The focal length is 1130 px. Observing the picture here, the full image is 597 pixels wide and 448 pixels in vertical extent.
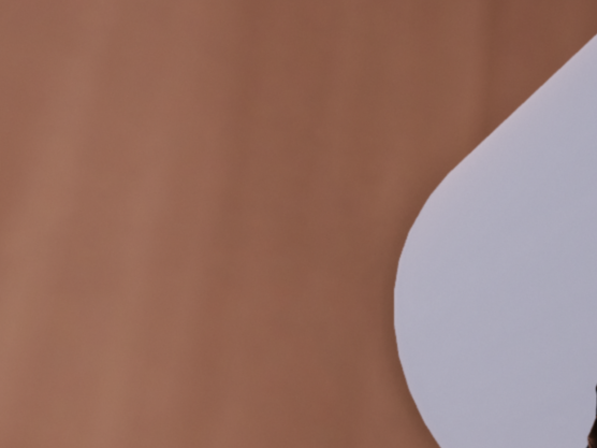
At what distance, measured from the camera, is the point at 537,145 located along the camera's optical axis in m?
0.185

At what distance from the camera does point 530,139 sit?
18.9 cm

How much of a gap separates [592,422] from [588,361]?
0.042 feet

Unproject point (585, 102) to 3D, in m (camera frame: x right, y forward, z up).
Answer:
(0.043, 0.173, 0.018)

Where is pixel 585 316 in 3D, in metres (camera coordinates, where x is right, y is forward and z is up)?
(0.042, 0.171, -0.014)

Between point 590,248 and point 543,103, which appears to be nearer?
point 590,248

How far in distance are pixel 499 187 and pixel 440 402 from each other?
0.150 feet

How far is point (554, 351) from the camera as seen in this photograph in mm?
181

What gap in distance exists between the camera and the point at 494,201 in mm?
195

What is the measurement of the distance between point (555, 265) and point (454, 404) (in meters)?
0.047

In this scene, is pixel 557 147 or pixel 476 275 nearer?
pixel 557 147

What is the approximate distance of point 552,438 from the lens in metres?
0.193

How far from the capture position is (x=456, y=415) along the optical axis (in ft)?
0.699

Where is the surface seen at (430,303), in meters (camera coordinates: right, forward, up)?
(0.025, 0.215, -0.015)

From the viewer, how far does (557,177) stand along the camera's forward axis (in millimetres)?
175

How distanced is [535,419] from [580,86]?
0.184ft

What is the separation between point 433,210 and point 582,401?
5.8 centimetres

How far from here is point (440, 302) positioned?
211 mm

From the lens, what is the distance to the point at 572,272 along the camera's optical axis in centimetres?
17.2

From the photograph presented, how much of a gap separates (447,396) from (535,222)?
0.155ft
